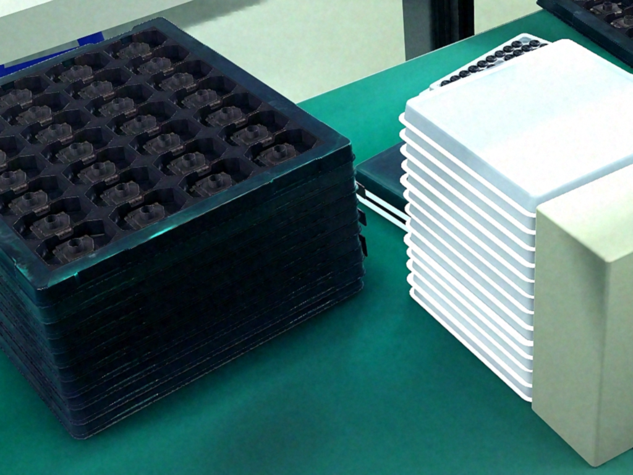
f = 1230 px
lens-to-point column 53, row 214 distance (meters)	1.2
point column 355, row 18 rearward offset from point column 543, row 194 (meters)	2.5
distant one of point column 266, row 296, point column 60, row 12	point column 266, row 296
